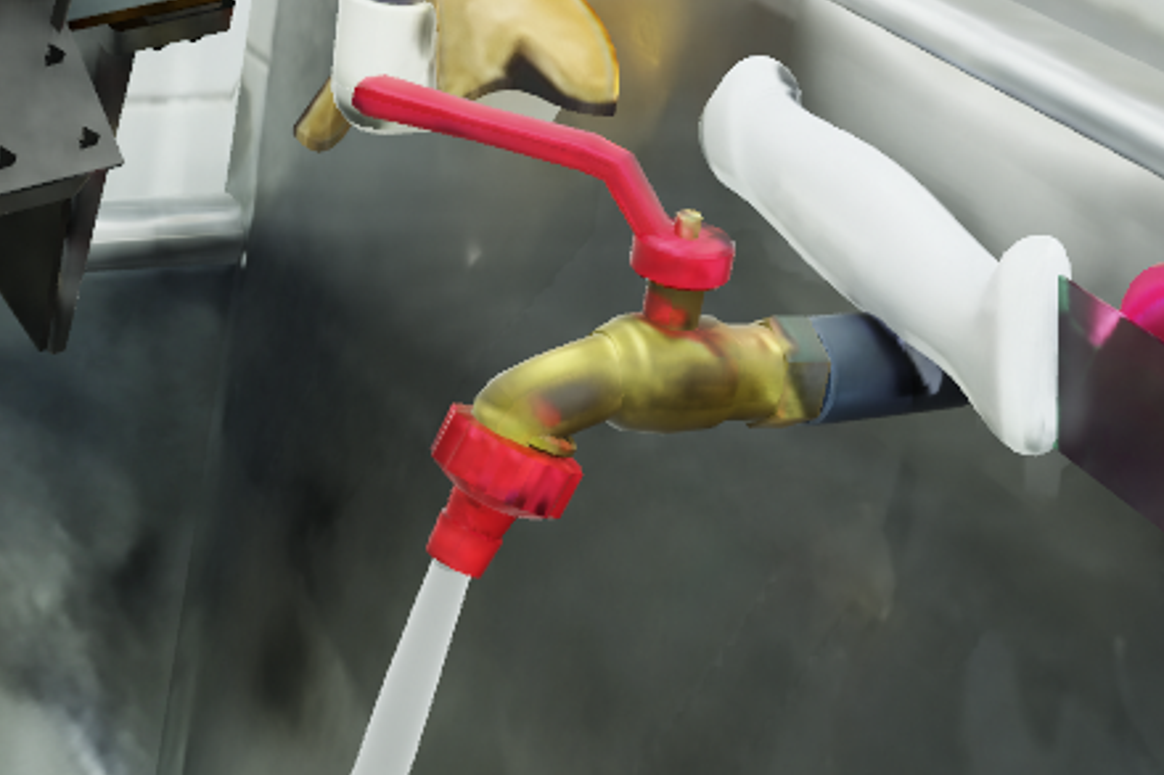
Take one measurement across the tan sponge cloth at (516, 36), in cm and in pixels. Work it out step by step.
True size ≈ 5.1 cm
Edges: (436, 27), (613, 49)
Apparent size = √((613 - 436)² + (49 - 27)²) = 178 px
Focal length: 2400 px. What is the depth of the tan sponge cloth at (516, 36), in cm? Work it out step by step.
Distance = focal length × true size / apparent size = 2400 × 5.1 / 178 = 68.8 cm
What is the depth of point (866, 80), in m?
0.617
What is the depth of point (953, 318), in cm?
54.2
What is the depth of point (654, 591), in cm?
72.6
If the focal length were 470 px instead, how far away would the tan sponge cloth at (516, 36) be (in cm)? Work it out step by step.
Distance = focal length × true size / apparent size = 470 × 5.1 / 178 = 13.5 cm
